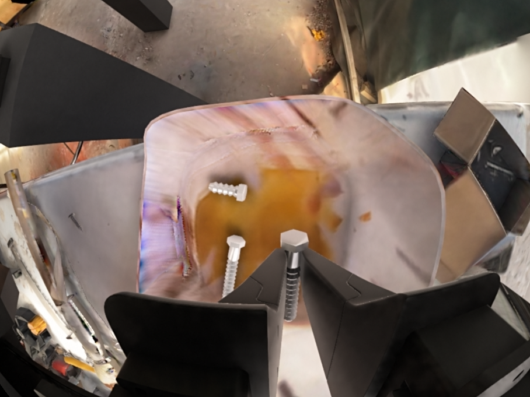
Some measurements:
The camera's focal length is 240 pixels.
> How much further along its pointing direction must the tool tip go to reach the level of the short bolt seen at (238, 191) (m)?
Close to 0.039m.
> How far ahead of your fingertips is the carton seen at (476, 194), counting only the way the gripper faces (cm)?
2.0cm.
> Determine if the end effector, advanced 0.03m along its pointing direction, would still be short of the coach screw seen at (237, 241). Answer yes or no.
Yes
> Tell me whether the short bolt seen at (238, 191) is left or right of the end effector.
Left, I think.
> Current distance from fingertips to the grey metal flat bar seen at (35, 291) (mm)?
Around 334mm, I'd say.
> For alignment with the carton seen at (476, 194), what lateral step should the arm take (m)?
From here, 0.131m to the right.
